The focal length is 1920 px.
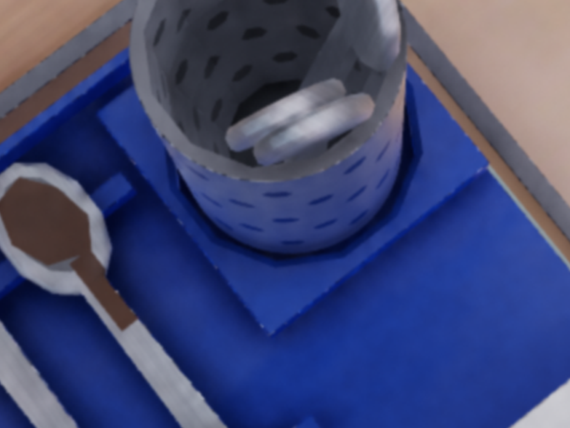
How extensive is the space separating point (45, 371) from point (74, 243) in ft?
0.115

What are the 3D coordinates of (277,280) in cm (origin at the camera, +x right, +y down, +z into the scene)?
(-0.2, 1.7, 49.0)

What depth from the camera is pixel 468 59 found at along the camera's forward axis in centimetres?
56.8

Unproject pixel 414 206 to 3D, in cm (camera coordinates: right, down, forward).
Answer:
(3.3, -0.2, 49.2)

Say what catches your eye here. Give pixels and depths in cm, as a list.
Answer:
- dirty spoon [48,202]: 49.3 cm

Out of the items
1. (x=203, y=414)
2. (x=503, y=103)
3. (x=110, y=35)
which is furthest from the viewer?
(x=503, y=103)

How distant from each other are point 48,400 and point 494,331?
0.115 meters

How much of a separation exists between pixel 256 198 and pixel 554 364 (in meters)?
0.116

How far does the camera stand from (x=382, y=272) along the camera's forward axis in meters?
0.498

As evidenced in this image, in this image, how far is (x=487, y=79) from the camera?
567 mm

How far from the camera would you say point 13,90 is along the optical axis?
20.46 inches

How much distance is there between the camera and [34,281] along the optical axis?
1.610 feet

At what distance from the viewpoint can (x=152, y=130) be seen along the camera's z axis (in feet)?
1.634

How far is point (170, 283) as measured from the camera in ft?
1.643

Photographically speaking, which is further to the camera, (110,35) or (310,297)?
(110,35)

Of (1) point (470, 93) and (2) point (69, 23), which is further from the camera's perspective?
(2) point (69, 23)

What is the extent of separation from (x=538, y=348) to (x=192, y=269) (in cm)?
9.2

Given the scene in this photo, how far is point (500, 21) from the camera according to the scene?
1.868ft
